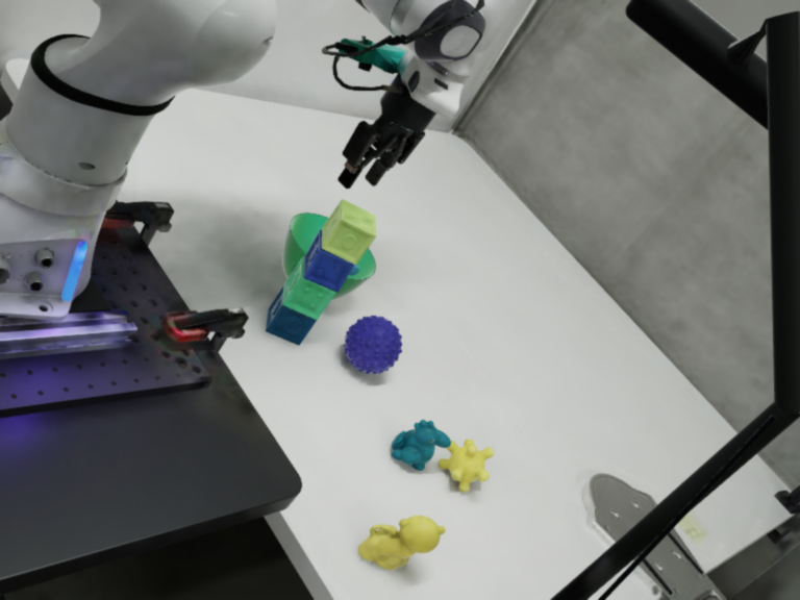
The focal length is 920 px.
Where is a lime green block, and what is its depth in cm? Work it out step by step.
Position in the image: (341, 228)
Edges: (336, 256), (360, 208)
Size in pixels = √((360 - 336)² + (256 - 208)²) = 54 px
Actual size ≈ 7.5 cm
Distance from the camera = focal length · actual size / size in pixels = 920 · 7.5 / 54 = 127.8 cm
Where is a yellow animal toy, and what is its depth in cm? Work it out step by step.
Position in the image: (401, 542)
Edges: (359, 553), (444, 532)
Size in pixels = √((444 - 359)² + (553 - 532)²) = 88 px
Actual size ≈ 10.2 cm
Distance from the camera = focal length · actual size / size in pixels = 920 · 10.2 / 88 = 106.6 cm
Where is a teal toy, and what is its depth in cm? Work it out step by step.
Position in the image: (404, 448)
Edges: (401, 460), (436, 429)
Size in pixels = √((436 - 401)² + (460 - 429)²) = 47 px
Actual size ≈ 6.3 cm
Distance from the camera = focal length · actual size / size in pixels = 920 · 6.3 / 47 = 123.3 cm
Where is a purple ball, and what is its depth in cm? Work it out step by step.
Position in the image: (378, 354)
Edges: (343, 344), (401, 344)
Size in pixels = 401 - 343 = 58 px
Actual size ≈ 8.4 cm
Distance from the camera = focal length · actual size / size in pixels = 920 · 8.4 / 58 = 133.2 cm
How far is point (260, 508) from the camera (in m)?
0.911
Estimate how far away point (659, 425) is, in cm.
177.1
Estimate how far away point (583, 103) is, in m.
2.161
